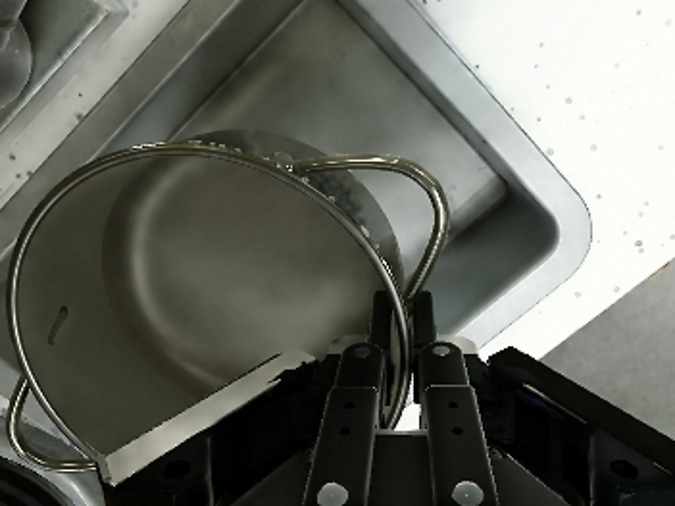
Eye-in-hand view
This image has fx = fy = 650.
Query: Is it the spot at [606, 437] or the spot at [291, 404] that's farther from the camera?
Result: The spot at [291, 404] lies farther out.
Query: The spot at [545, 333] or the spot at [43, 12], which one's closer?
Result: That's the spot at [43, 12].
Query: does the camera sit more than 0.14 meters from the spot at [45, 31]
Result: Yes
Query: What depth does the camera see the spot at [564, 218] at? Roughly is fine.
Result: About 0.26 meters.
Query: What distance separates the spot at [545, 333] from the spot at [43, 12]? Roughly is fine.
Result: About 0.24 meters apart.
